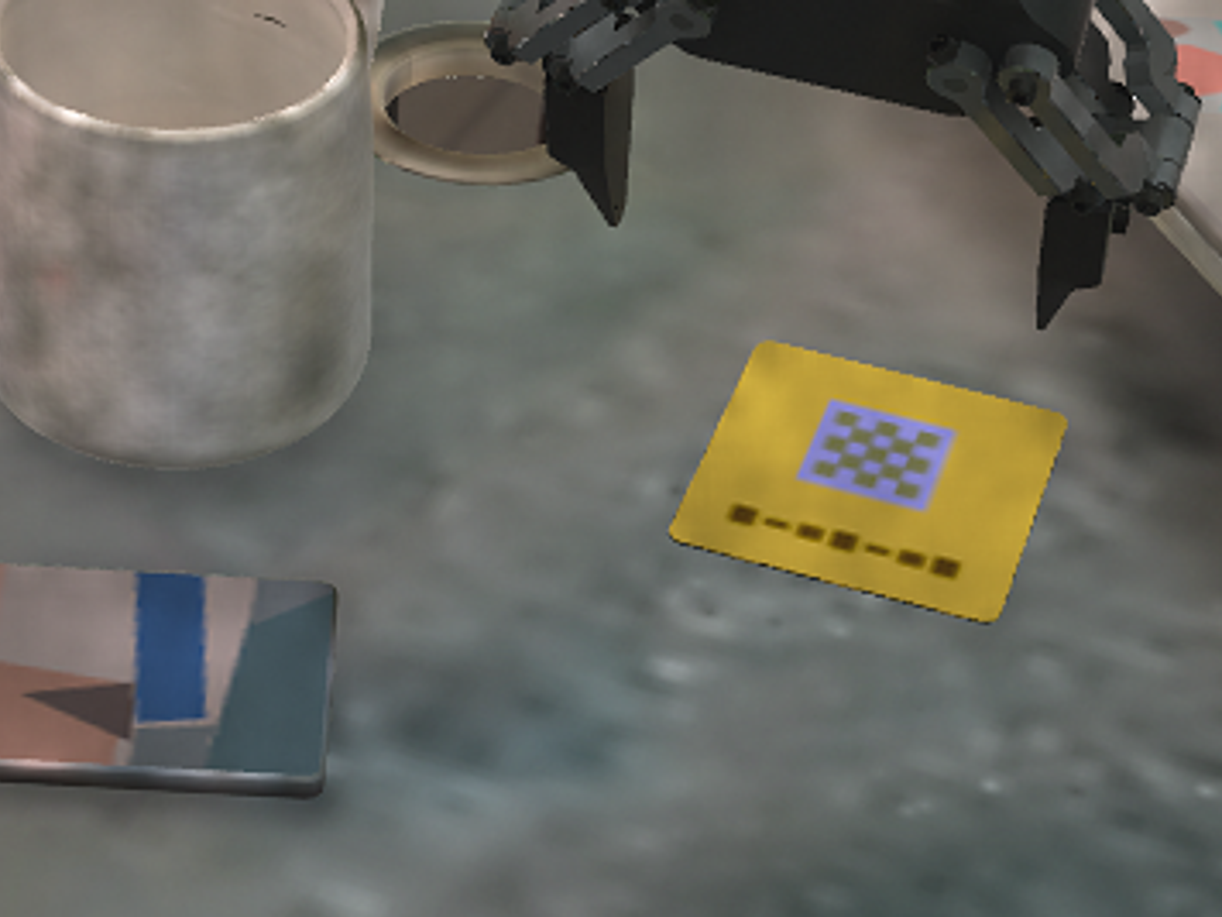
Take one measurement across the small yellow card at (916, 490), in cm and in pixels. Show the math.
Real size ≈ 7.8 cm
Opposite edges: (710, 436), (1032, 521)
Size in pixels = sqrt((1032 - 710)^2 + (521 - 436)^2) = 333 px
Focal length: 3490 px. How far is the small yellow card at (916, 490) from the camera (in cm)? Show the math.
Depth = focal length * real size / size in pixels = 3490 * 7.8 / 333 = 81.7 cm
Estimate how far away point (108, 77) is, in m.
0.832
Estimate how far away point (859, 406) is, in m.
0.839
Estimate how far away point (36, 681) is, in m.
0.746
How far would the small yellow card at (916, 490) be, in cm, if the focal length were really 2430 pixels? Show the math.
Depth = focal length * real size / size in pixels = 2430 * 7.8 / 333 = 56.9 cm
